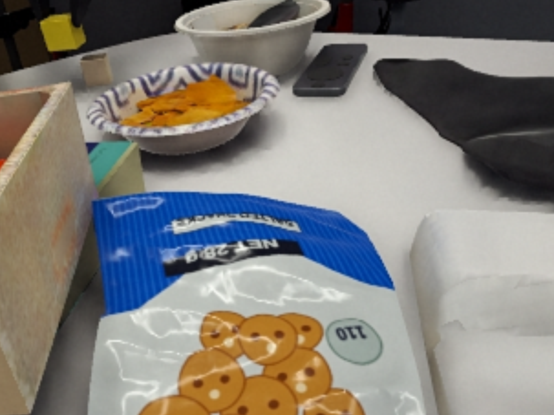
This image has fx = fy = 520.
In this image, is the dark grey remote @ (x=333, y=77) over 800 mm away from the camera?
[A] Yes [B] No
B

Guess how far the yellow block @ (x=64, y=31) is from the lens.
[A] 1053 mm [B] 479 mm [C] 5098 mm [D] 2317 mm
B

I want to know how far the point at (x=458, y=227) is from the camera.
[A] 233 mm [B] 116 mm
A

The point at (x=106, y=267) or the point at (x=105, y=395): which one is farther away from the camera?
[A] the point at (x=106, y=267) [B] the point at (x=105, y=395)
A

